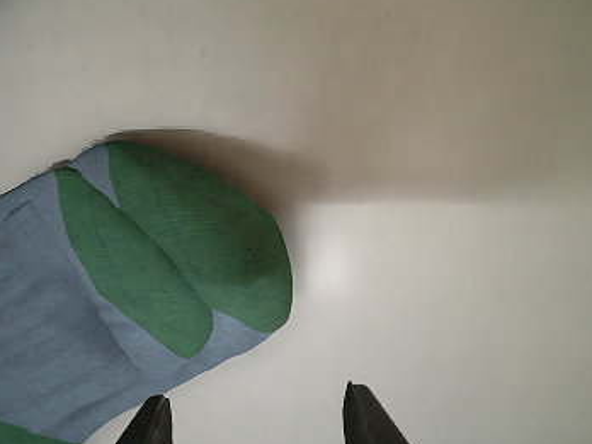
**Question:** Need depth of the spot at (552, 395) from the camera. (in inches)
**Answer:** 7.8in.

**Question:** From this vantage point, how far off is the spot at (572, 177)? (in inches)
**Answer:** 6.3in.

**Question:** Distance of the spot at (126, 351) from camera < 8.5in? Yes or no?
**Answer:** Yes.

